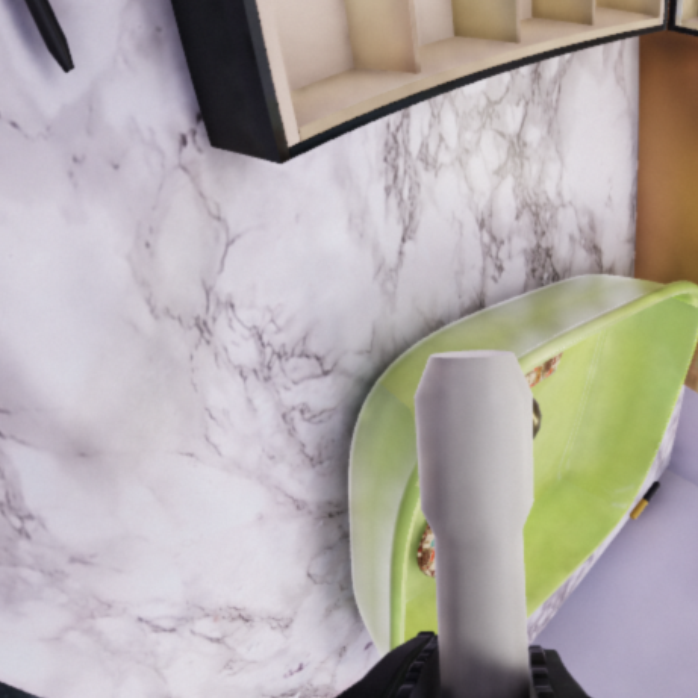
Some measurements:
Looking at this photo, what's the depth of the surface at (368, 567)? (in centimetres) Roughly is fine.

Estimated at 34 centimetres.

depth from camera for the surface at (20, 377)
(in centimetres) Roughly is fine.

21 centimetres from the camera.

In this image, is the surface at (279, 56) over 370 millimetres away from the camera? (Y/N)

N.

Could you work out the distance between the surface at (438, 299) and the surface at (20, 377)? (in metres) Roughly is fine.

Around 0.23 metres.

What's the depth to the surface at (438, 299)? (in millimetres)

The camera is 349 millimetres from the surface at (438, 299).

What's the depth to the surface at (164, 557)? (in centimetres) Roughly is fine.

About 28 centimetres.

